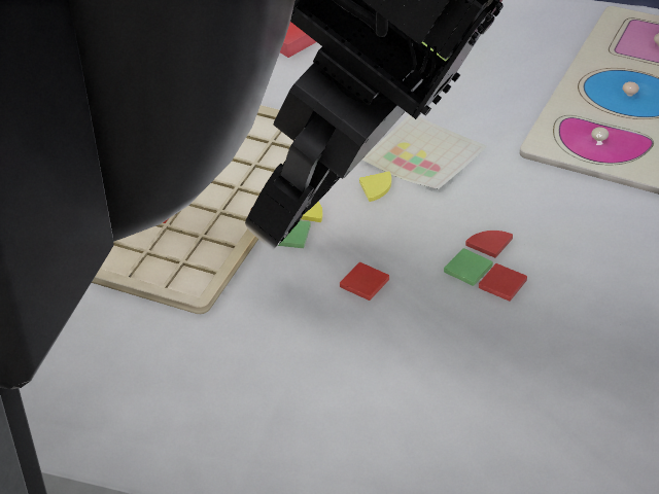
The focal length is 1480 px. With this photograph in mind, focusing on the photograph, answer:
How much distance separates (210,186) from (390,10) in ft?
1.09

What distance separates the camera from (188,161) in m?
0.61

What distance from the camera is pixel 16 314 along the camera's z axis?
52.7 cm

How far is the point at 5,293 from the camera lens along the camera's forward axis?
1.698ft

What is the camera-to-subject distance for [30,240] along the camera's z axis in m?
0.53

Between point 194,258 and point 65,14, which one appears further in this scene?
point 194,258

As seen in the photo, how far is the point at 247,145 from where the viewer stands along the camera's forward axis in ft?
3.73

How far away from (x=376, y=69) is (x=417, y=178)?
267 millimetres

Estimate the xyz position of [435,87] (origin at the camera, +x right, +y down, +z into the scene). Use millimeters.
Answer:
(59, -89, 827)

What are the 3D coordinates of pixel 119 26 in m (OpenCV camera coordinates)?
(-0.076, -0.080, 0.535)

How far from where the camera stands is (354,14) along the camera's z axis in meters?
0.85

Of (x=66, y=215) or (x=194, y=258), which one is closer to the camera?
(x=66, y=215)

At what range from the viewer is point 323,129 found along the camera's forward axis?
34.73 inches

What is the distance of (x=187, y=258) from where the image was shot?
3.422 ft

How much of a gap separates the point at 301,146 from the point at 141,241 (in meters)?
0.22

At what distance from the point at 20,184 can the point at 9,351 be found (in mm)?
65

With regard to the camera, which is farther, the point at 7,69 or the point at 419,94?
the point at 419,94
